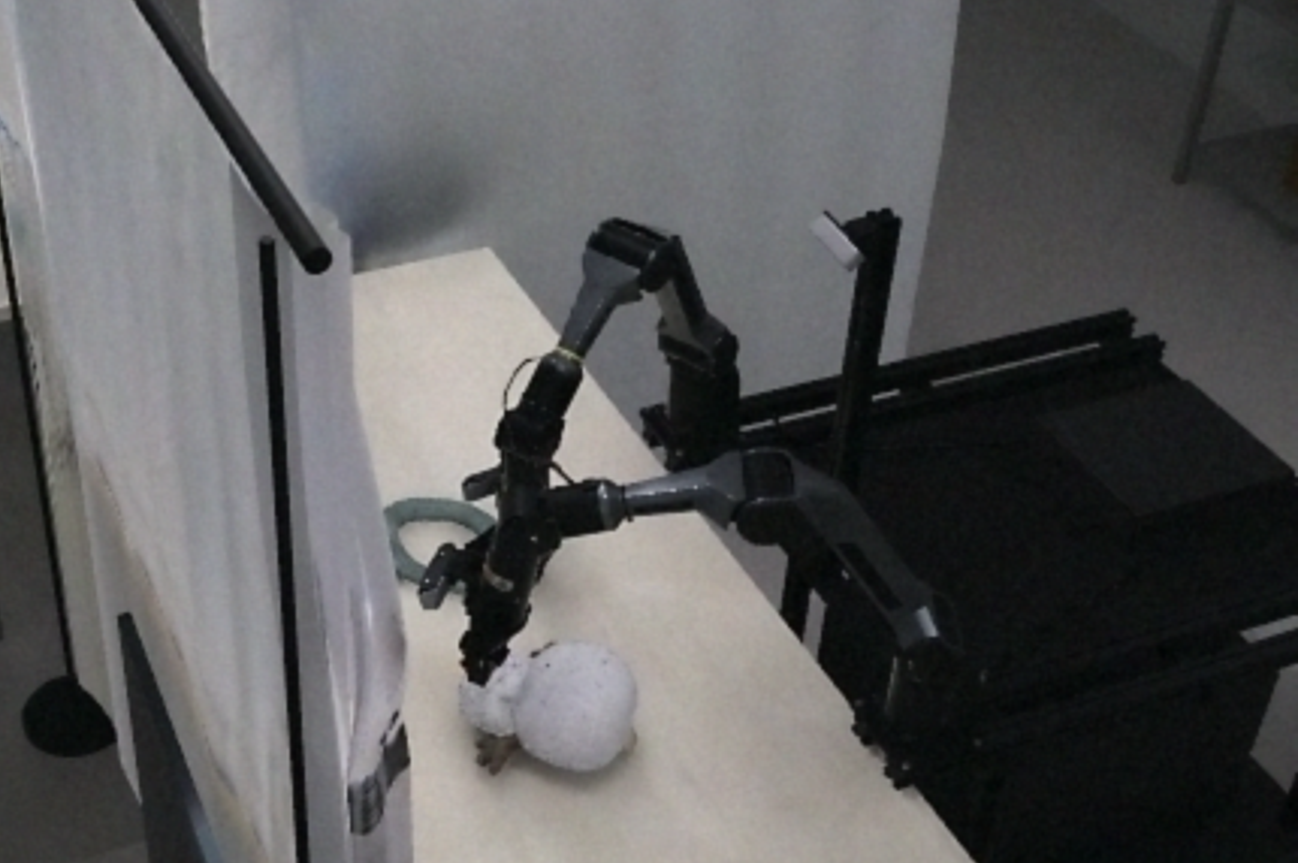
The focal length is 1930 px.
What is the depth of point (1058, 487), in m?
2.65
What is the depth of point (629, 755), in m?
2.23
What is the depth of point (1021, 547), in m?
2.54
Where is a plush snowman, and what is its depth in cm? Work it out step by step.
Pixel: (547, 707)
Endpoints: (471, 723), (639, 695)
Apparent span = √((639 − 471)² + (723 − 695)²) = 170 px
True span ≈ 19.7 cm
Depth = focal length × true span ÷ apparent span = 1930 × 19.7 ÷ 170 = 223.7 cm
